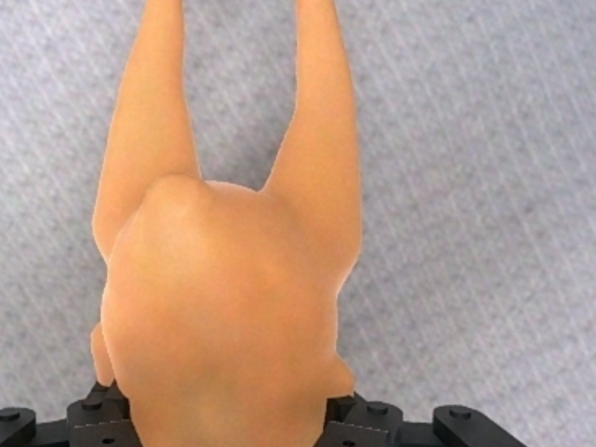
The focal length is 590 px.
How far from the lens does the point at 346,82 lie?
173 mm

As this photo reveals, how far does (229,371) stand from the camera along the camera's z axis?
13.2cm

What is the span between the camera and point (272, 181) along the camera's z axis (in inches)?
6.62

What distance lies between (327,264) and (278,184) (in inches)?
1.05

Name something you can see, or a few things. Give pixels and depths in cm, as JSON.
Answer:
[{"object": "orange rubber chicken", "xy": [273, 270], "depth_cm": 13.3}]

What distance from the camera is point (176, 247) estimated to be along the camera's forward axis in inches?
4.90

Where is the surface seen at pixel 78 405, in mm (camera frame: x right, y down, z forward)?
(-53, 45, 138)

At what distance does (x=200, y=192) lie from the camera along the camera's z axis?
125 millimetres

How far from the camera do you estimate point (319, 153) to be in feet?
0.541

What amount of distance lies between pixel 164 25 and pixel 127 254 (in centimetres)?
7.2

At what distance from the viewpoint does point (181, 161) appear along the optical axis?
0.163m

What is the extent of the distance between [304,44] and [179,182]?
0.071m

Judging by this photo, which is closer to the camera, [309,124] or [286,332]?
[286,332]

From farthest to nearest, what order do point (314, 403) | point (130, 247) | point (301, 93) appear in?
point (301, 93) → point (314, 403) → point (130, 247)

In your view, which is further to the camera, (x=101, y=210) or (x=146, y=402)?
(x=101, y=210)

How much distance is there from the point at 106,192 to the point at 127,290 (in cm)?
4.1

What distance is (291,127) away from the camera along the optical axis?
173 mm

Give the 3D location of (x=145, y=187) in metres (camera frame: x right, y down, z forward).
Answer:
(-0.042, -0.010, 0.156)
